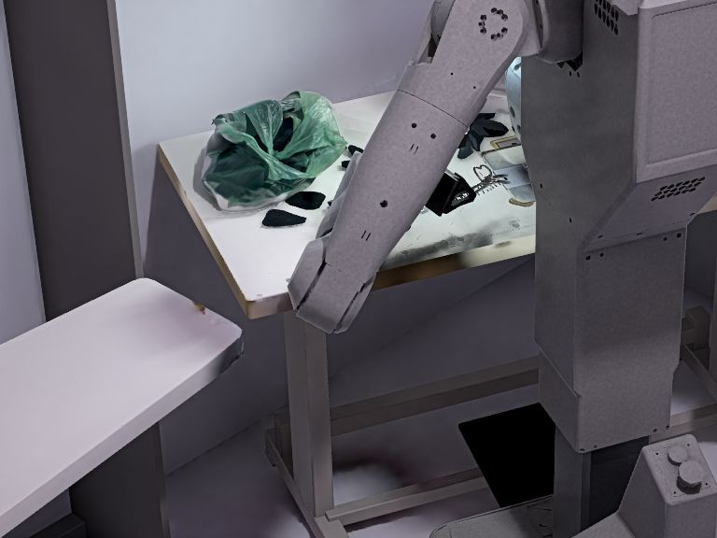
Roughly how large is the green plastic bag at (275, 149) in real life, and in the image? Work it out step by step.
Physical span ≈ 26.0 cm
Edges: (201, 174), (343, 127)
Apparent span = √((343 − 201)² + (174 − 127)²) = 150 px
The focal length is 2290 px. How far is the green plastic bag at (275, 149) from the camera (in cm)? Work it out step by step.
Depth = focal length × physical span / apparent span = 2290 × 26.0 / 150 = 396.9 cm
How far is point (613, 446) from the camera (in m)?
3.649
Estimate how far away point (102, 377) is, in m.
3.500
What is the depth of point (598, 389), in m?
3.546
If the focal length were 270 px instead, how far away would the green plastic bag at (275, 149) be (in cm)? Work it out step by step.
Depth = focal length × physical span / apparent span = 270 × 26.0 / 150 = 46.8 cm
